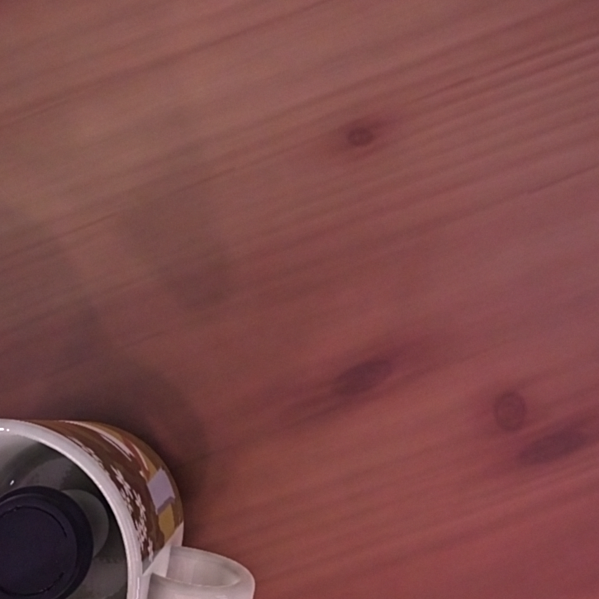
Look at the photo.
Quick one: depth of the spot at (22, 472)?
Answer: I'd estimate 28.6 centimetres.
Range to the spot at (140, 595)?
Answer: The spot at (140, 595) sits about 21.0 centimetres away.
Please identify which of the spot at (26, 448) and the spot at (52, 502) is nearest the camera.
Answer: The spot at (52, 502), by the look of it.
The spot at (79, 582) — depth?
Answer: About 24.4 centimetres from the camera.
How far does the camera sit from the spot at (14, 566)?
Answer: I'd say 24.3 centimetres.
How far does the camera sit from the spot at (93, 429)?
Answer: That's 25.6 centimetres.
